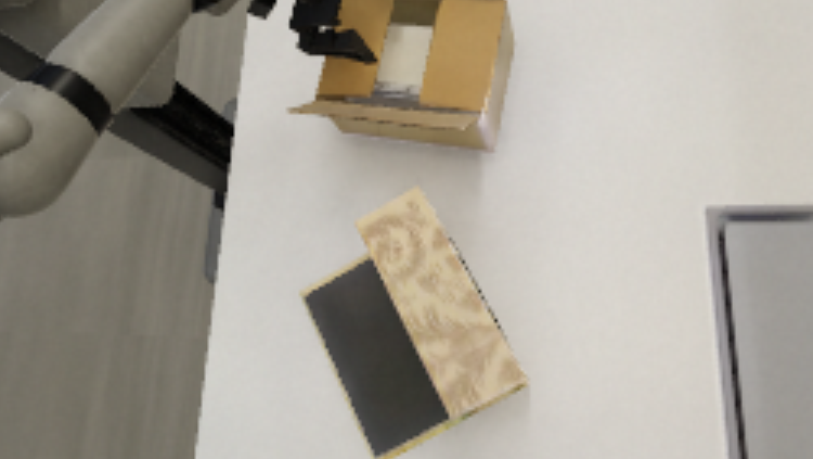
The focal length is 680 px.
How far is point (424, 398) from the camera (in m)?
0.791
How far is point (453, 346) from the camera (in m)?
0.686
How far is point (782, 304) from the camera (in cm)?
72.0
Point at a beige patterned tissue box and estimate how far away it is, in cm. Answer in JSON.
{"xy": [398, 382], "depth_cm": 80.5}
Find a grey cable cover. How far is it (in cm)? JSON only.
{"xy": [785, 441], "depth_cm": 68.4}
